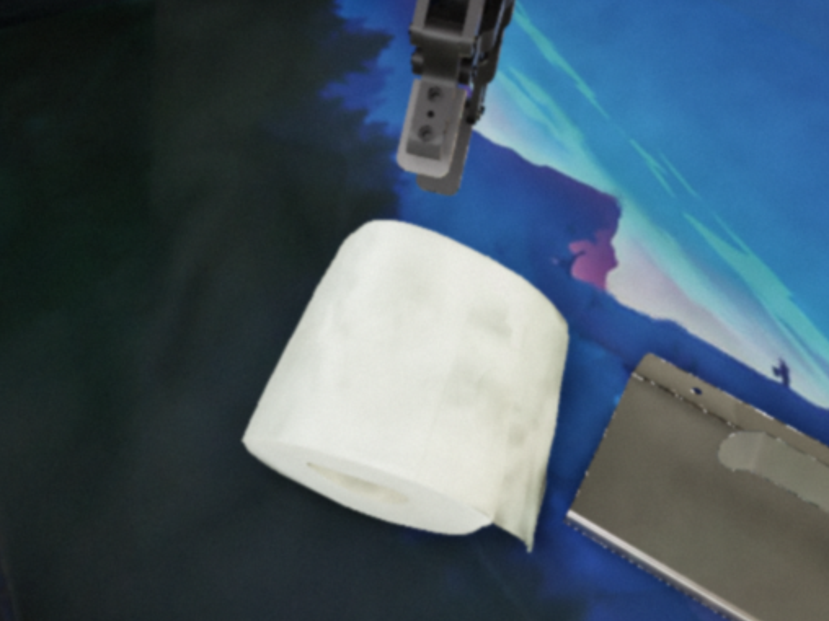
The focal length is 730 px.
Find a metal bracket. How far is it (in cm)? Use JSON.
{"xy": [718, 519], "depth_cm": 36.5}
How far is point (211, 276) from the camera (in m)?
0.418
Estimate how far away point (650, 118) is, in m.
0.509
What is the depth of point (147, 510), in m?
0.350
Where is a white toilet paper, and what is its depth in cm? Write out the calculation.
Location: (474, 351)
Endpoints: (376, 516), (494, 260)
Span in pixels = √((494 − 376)² + (516 − 260)²) = 282 px
Physical span ≈ 13.3 cm
Depth = focal length × physical span / span in pixels = 730 × 13.3 / 282 = 34.4 cm
